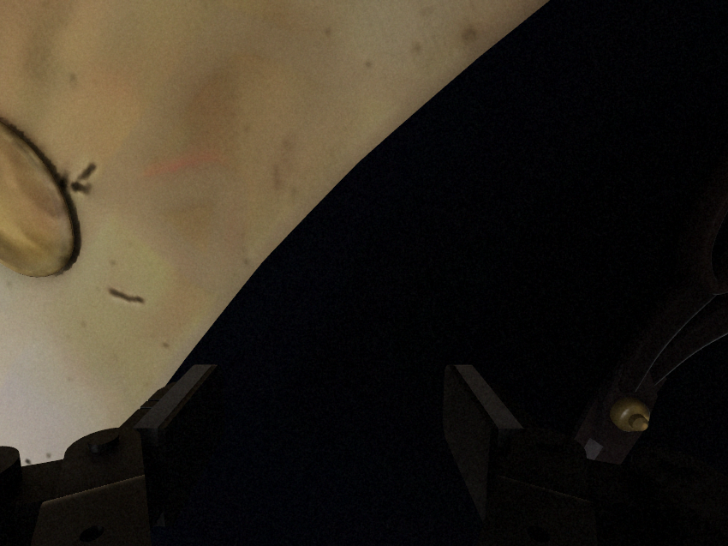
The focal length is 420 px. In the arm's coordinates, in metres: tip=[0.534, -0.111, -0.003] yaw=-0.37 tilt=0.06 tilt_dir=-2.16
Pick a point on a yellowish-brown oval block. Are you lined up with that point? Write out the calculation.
Yellowish-brown oval block: at (40, 237)
Where the gripper would land: (340, 314)
Gap right in the image ≈ -0.131 m
Gap up in the image ≈ 0.037 m
Image right, in the arm's axes = (cos(yaw), sin(yaw)) = (cos(-0.37), sin(-0.37)) = (0.932, -0.362)
Image up, in the arm's axes = (-sin(yaw), cos(yaw)) = (0.362, 0.932)
Move = gap right × image right + gap up × image up = -0.131 × (0.932, -0.362) + 0.037 × (0.362, 0.932) = (-0.109, 0.082) m
New position = tip + move = (0.534, -0.111) + (-0.109, 0.082) = (0.425, -0.029) m
Length of the move = √((-0.109)² + 0.082²) = 0.136 m
Lined up (within 0.02 m)? 0.136 ≥ 0.02, so no
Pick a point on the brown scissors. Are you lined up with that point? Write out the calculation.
Brown scissors: at (641, 367)
Where the gripper would land: (340, 314)
Gap right in the image ≈ 0.132 m
Gap up in the image ≈ -0.019 m
Image right, in the arm's axes = (cos(yaw), sin(yaw)) = (cos(-0.37), sin(-0.37)) = (0.932, -0.362)
Image up, in the arm's axes = (-sin(yaw), cos(yaw)) = (0.362, 0.932)
Move = gap right × image right + gap up × image up = 0.132 × (0.932, -0.362) + (-0.019) × (0.362, 0.932) = (0.116, -0.065) m
New position = tip + move = (0.534, -0.111) + (0.116, -0.065) = (0.650, -0.176) m
Length of the move = √(0.116² + (-0.065)²) = 0.133 m
Lined up (within 0.02 m)? 0.133 ≥ 0.02, so no
